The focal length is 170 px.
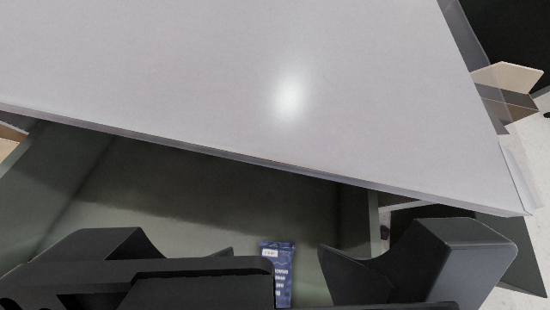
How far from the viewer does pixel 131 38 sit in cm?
16.3

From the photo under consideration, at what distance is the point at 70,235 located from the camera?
0.151ft

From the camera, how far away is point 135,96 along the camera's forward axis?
0.136m

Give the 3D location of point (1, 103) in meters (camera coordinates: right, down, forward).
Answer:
(-0.204, -0.038, 0.123)

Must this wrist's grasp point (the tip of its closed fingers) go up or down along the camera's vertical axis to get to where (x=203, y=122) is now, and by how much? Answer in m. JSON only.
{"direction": "up", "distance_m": 0.110}

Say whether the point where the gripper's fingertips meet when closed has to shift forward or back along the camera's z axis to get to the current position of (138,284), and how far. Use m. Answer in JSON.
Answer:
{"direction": "back", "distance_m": 0.112}

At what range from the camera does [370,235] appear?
0.241m

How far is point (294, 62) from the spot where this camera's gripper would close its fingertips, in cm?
18.4

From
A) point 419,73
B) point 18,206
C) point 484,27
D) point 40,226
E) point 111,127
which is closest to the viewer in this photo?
point 111,127

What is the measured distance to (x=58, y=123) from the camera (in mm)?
265

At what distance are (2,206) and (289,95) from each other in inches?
16.14

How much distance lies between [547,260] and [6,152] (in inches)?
104.38

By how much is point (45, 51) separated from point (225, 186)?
0.892 ft

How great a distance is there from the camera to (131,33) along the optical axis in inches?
6.53

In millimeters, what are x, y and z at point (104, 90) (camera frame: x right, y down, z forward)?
(-139, -52, 135)

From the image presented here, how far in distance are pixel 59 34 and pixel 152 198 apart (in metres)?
0.260

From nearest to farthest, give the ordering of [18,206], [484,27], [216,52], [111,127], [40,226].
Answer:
[111,127]
[216,52]
[18,206]
[40,226]
[484,27]

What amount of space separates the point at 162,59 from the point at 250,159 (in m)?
0.129

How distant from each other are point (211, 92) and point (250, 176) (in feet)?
0.774

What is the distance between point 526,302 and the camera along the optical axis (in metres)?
0.888

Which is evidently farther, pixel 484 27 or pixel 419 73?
pixel 484 27

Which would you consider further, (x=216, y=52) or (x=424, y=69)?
(x=424, y=69)

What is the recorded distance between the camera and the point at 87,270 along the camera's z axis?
36 mm

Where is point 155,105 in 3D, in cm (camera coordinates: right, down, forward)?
(-9.7, -4.0, 13.5)

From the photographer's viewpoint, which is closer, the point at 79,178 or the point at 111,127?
the point at 111,127

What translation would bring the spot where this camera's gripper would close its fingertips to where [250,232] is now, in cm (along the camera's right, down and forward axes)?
(-4.7, 6.4, 16.8)

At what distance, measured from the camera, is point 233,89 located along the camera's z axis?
0.150 metres
